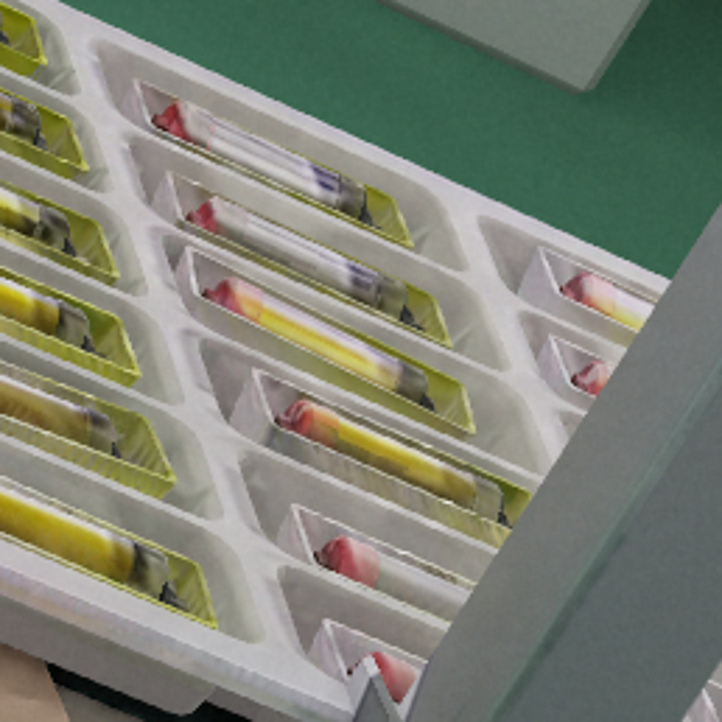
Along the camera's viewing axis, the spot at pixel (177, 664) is 1.40 metres out.
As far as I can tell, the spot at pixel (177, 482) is 1.49 metres from the camera.
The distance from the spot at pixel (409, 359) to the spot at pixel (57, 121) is 0.10 metres.
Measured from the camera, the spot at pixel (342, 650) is 1.45 metres away.
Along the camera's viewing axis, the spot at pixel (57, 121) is 1.62 metres out.
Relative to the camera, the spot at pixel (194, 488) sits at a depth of 1.48 metres.
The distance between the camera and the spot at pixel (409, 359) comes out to 1.61 metres.
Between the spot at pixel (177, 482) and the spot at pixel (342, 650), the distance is 0.06 metres.
